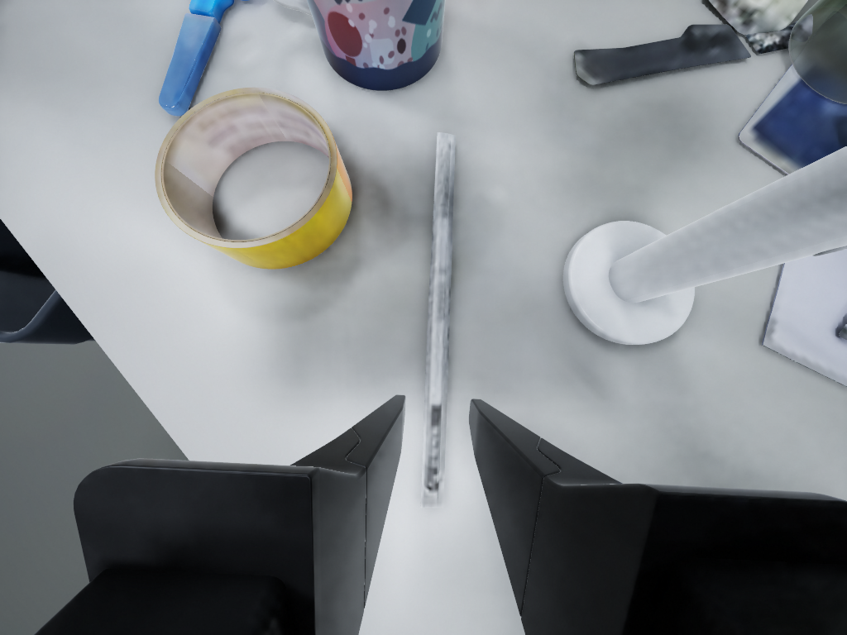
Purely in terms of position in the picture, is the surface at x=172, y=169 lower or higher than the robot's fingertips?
In the picture, the surface at x=172, y=169 appears higher than the robot's fingertips.
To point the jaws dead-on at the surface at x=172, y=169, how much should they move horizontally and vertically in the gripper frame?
It's 13.2 centimetres to the left and 10.7 centimetres up in the gripper's frame.
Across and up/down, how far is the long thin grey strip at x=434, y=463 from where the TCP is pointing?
0.0 centimetres to the left and 4.0 centimetres down.
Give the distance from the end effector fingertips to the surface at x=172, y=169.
17.6 centimetres from the fingertips.
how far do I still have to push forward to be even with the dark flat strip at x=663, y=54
About 10.2 centimetres, forward only.
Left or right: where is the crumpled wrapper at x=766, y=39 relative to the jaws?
My answer: right.
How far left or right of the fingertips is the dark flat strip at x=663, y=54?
I'd say 15.6 centimetres to the right.
